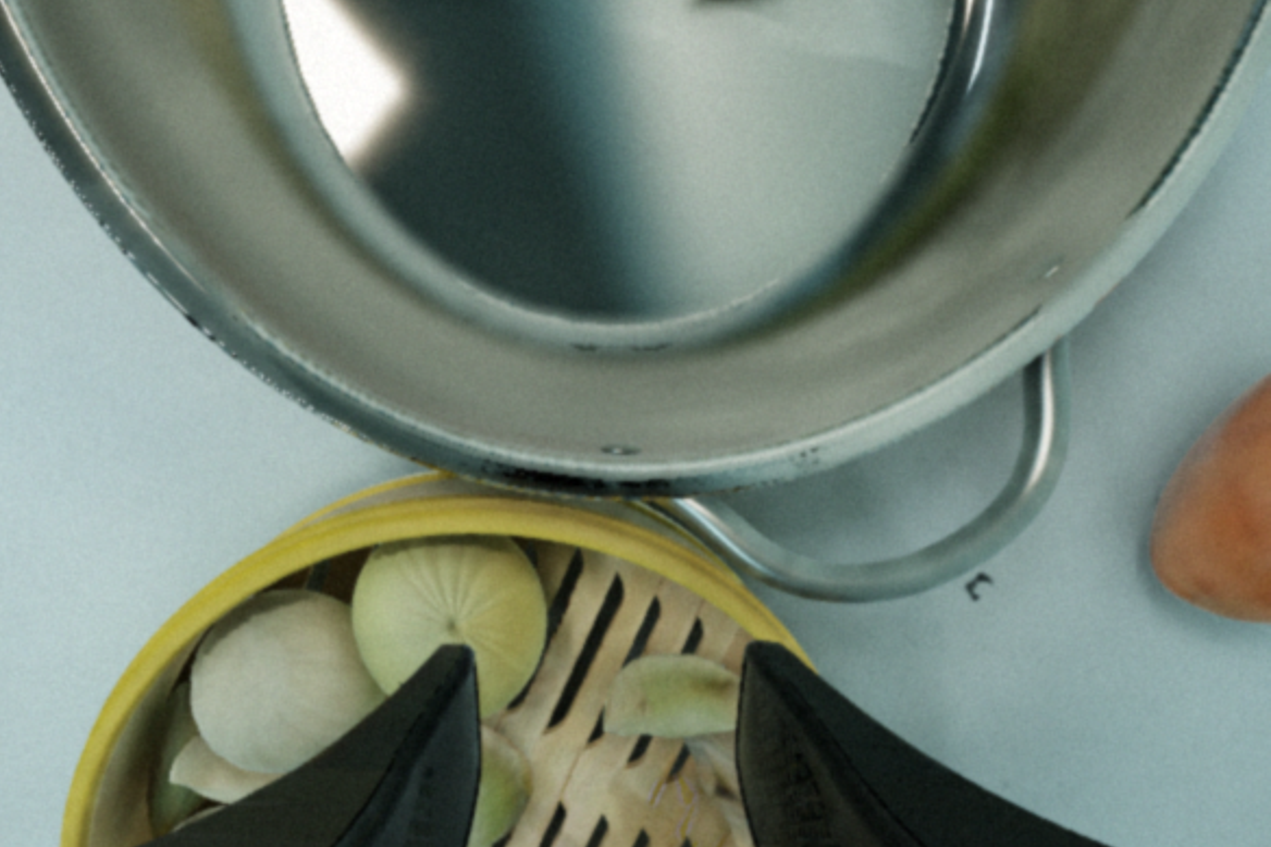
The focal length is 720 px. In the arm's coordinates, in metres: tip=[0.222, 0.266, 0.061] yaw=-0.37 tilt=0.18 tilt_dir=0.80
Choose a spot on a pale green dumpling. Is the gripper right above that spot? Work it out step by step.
Pale green dumpling: at (688, 695)
Spot straight below the gripper: (573, 549)
Error right in the image ≈ 0.033 m
Error up in the image ≈ -0.040 m
Image right, in the arm's axes = (cos(yaw), sin(yaw)) = (cos(-0.37), sin(-0.37)) = (0.932, -0.362)
Image up, in the arm's axes = (-sin(yaw), cos(yaw)) = (0.362, 0.932)
Move = error right × image right + error up × image up = 0.033 × (0.932, -0.362) + (-0.040) × (0.362, 0.932) = (0.016, -0.049) m
New position = tip + move = (0.222, 0.266) + (0.016, -0.049) = (0.238, 0.217) m
Length of the move = √(0.016² + (-0.049)²) = 0.052 m
Lined up (within 0.02 m)? 0.052 ≥ 0.02, so no
